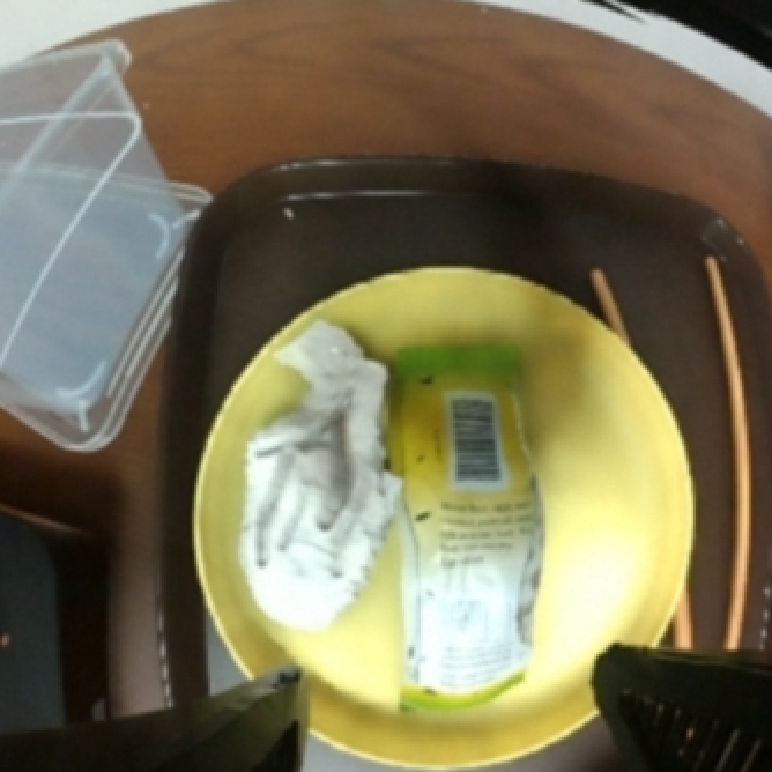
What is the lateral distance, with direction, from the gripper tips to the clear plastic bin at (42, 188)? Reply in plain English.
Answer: Measured left/right from the fingertips, the clear plastic bin at (42, 188) sits 11.8 centimeters to the left.
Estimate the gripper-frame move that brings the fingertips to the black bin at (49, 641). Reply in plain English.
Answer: The hand-frame displacement from the fingertips to the black bin at (49, 641) is 18.0 centimeters to the left, 5.3 centimeters down and 7.2 centimeters forward.
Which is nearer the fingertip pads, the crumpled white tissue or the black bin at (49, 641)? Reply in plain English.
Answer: Of the crumpled white tissue and the black bin at (49, 641), the fingers are closer to the crumpled white tissue.
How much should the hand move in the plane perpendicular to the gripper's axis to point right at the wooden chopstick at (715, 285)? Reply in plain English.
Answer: Lining up the fingers on the wooden chopstick at (715, 285) means moving them 15.7 centimeters to the right and 12.5 centimeters up.
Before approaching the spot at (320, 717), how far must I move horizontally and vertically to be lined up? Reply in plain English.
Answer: The gripper is lined up with the spot at (320, 717) once it moves 4.0 centimeters to the left and 5.3 centimeters down.
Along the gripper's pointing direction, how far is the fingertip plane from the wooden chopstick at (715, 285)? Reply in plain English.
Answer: In the pointing direction, the distance still to close between the jaws and the wooden chopstick at (715, 285) is 9.7 centimeters.
